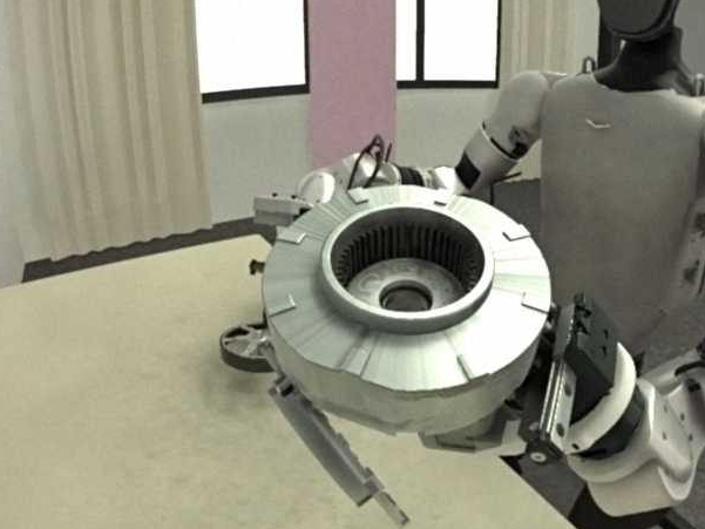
depth of the motor housing near (435,243)
No need to be exact.
19 centimetres.
How far is the spot at (363,400) from where the picture was taken? No need to be exact.
15 centimetres.
the depth at the spot at (116,365)? No need to be exact.
57 centimetres.
What's the camera's distance to the spot at (24,306)? No need to be exact.
70 centimetres.
how far away is the spot at (702,270) from the camera in this shot
No need to be exact.
48 centimetres.
Give me the range from the camera to the spot at (48,408). No need to be exact.
49 centimetres.
Quick check: how far is the motor housing near (435,243) from the spot at (24,306)? No need to be exact.
73 centimetres.
which one closer to camera, the spot at (122,402) or the spot at (273,504)?
The spot at (273,504).
